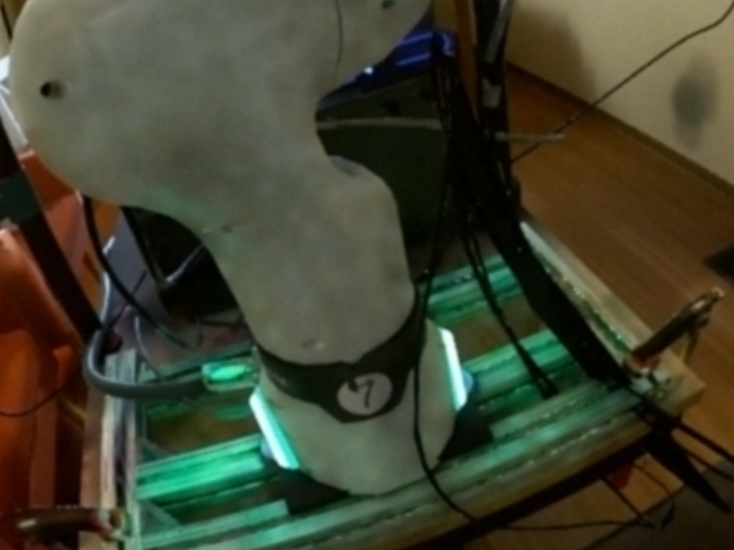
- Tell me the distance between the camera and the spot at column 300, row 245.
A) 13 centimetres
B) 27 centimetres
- B
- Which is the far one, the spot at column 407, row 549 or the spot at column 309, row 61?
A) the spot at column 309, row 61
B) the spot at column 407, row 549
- B
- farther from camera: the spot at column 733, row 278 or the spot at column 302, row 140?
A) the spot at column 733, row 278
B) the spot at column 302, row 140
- A
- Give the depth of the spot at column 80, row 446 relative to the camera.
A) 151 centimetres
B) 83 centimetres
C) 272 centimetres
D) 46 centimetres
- A
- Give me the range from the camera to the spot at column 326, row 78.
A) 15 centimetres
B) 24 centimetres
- B
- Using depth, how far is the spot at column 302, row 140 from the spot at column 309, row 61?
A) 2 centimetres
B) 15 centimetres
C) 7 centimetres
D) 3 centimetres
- D
